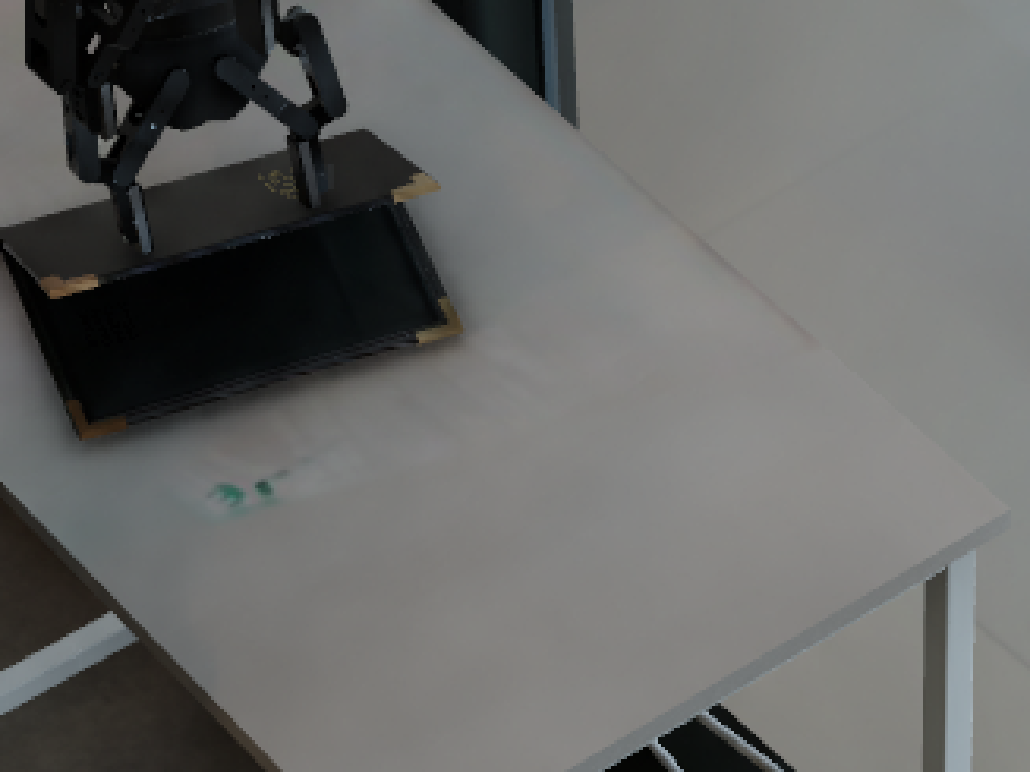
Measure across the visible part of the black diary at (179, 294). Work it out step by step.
True size ~ 21.6 cm
Endpoints: (35, 336), (415, 227)
Size in pixels = sqrt((415 - 35)**2 + (336 - 227)**2) = 395 px
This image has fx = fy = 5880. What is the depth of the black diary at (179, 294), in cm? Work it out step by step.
Depth = focal length * true size / size in pixels = 5880 * 21.6 / 395 = 321.5 cm
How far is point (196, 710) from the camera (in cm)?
396.0
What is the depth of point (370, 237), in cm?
320.7
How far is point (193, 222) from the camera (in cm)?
313.2
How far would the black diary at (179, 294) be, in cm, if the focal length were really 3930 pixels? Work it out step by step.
Depth = focal length * true size / size in pixels = 3930 * 21.6 / 395 = 214.9 cm
